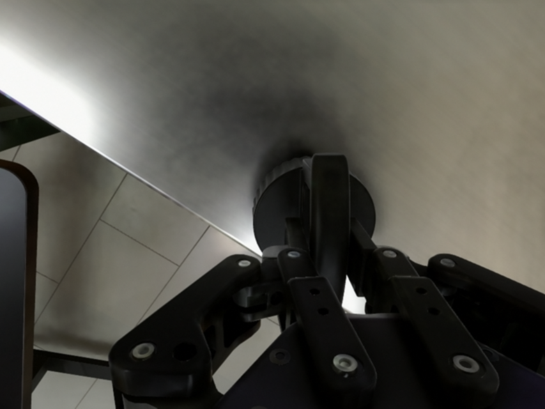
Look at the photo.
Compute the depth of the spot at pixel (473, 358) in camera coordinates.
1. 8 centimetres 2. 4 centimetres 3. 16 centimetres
1
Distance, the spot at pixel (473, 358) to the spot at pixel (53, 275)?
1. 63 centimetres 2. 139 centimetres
2
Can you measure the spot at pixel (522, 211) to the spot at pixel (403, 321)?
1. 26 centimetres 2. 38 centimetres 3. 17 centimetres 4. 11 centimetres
3
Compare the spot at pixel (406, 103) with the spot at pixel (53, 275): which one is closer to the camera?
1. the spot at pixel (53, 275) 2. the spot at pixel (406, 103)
2
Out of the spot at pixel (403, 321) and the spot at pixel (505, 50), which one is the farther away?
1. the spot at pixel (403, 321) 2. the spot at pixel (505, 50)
2
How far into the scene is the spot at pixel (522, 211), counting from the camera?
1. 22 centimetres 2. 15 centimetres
1
